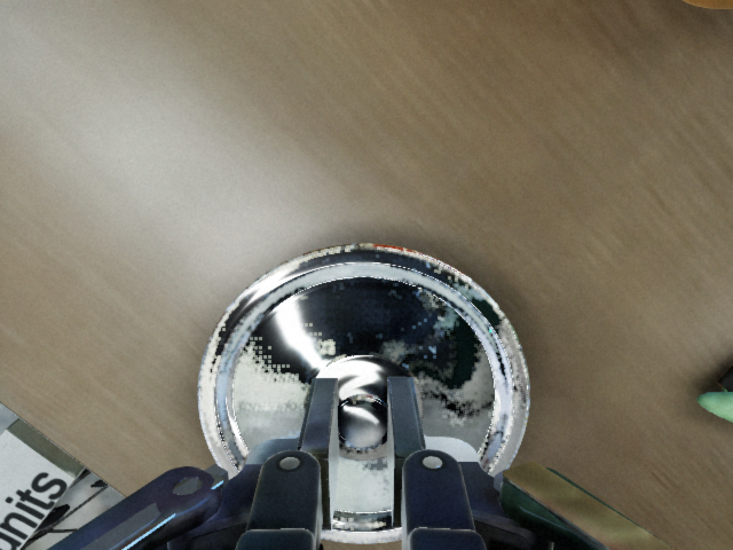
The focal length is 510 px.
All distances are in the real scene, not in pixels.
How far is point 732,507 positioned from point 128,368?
0.22m

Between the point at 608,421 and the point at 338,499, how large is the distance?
0.10 m

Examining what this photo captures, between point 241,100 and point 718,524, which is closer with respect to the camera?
point 241,100

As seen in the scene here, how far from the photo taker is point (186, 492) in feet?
0.31

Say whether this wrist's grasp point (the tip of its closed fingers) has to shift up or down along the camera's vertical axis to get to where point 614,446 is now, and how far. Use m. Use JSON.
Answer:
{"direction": "down", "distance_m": 0.021}

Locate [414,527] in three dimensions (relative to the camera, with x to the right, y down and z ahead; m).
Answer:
(0.008, 0.043, 0.086)

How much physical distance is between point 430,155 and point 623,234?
6.6 cm

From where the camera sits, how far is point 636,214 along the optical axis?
0.515ft

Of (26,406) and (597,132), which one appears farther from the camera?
(26,406)

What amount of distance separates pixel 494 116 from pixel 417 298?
0.06 m

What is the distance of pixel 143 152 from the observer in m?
0.15

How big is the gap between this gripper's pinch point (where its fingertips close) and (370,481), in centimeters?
2.8

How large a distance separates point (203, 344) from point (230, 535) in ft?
0.28

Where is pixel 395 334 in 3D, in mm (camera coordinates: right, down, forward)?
(8, 17, 146)

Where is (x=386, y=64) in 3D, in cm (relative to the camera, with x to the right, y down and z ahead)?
(0.6, -6.1, 14.7)

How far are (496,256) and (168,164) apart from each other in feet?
0.35

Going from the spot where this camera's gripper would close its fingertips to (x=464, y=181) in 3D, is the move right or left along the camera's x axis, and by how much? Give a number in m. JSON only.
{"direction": "right", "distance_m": 0.031}

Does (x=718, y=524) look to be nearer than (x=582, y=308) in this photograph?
No

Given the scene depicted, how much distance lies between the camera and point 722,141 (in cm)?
15.1

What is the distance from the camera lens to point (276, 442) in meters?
0.12

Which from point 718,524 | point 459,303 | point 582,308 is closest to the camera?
point 459,303

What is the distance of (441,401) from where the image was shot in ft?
0.50

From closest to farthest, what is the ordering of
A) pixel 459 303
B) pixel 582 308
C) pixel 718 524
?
pixel 459 303 → pixel 582 308 → pixel 718 524

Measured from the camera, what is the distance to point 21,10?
0.475 ft

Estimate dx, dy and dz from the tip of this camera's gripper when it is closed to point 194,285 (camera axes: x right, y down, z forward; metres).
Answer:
(-0.055, -0.036, 0.017)

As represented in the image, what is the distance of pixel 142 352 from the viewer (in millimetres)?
172

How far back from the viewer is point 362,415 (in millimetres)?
140
